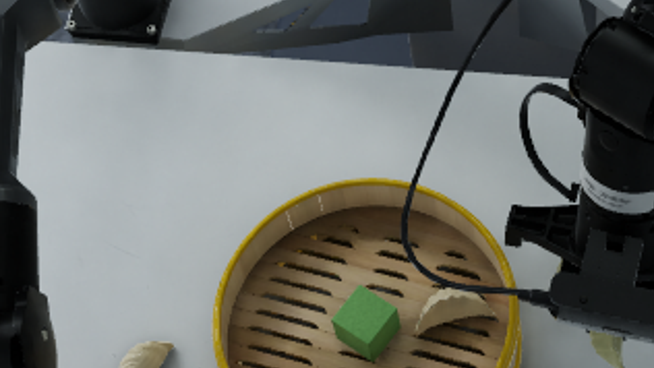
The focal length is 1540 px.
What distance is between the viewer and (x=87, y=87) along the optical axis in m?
1.296

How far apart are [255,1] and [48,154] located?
22.3 cm

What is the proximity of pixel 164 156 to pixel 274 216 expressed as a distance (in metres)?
0.155

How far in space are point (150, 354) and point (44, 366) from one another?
0.940ft

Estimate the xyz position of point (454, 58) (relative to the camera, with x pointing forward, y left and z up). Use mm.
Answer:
(1653, -137, 135)

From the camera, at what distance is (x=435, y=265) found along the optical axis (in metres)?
1.146

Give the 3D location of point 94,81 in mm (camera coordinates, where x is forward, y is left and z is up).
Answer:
(1299, 195, 86)

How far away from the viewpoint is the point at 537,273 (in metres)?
1.160

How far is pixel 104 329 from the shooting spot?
118.5 centimetres

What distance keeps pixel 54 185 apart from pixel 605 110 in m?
0.544

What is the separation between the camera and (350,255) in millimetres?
1159

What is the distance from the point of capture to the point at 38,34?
3.069 feet

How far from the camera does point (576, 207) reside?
0.988 metres

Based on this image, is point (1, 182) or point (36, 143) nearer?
point (1, 182)

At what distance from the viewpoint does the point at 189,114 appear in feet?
4.167
